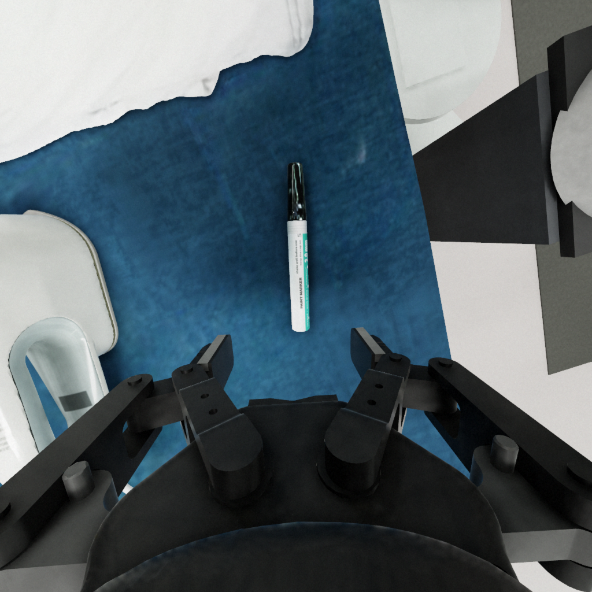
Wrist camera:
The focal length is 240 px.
Of the surface at (x=1, y=335) and the surface at (x=556, y=198), the more remote from the camera is the surface at (x=556, y=198).
Of the two, the surface at (x=572, y=74) and the surface at (x=18, y=345), the one nearest the camera is the surface at (x=18, y=345).
Relative to the camera, the surface at (x=299, y=232) sits at a depth of 20 centimetres.
Straight-line distance, the surface at (x=556, y=198) to the surface at (x=572, y=74): 9 centimetres.
The surface at (x=290, y=199) lies at roughly 19 centimetres from the camera.
The depth at the surface at (x=89, y=384) is 20 centimetres.
